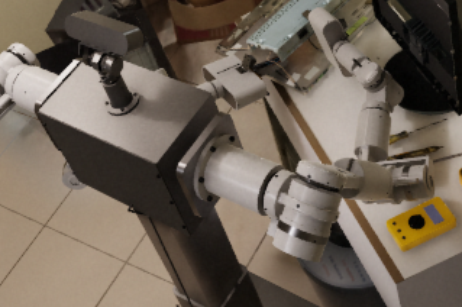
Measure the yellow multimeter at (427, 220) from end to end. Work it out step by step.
True size ≈ 13.0 cm
Edge pixels: (393, 237), (449, 210)
Size in pixels = √((449 − 393)² + (237 − 210)²) = 62 px
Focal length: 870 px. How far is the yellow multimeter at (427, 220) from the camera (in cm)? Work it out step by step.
Depth = focal length × true size / size in pixels = 870 × 13.0 / 62 = 182.4 cm
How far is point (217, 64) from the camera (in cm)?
215.7
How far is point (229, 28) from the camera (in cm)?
384.4
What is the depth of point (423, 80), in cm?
203.6
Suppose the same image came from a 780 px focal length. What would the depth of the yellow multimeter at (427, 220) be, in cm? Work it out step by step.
Depth = focal length × true size / size in pixels = 780 × 13.0 / 62 = 163.5 cm
